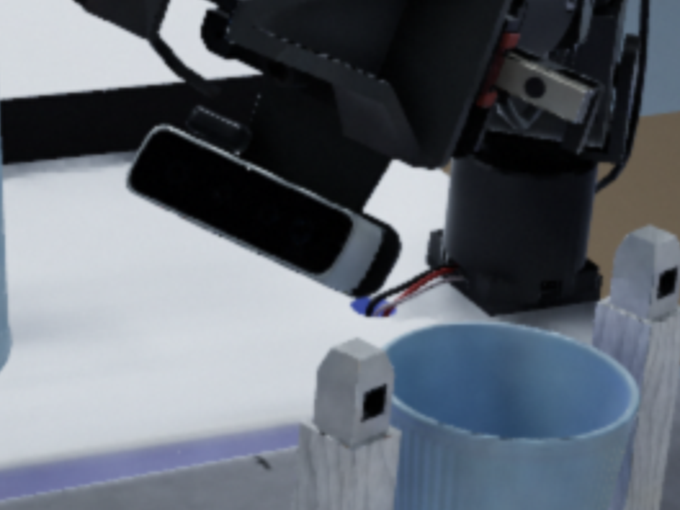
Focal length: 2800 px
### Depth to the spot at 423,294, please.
About 1189 mm.

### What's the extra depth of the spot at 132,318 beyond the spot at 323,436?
335 mm.

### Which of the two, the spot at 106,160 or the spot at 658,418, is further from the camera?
It would be the spot at 106,160.

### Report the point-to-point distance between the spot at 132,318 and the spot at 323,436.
Roughly 346 mm in a straight line.

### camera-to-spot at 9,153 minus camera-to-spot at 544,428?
About 360 mm further away.

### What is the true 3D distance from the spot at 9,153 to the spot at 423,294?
It's about 209 mm.

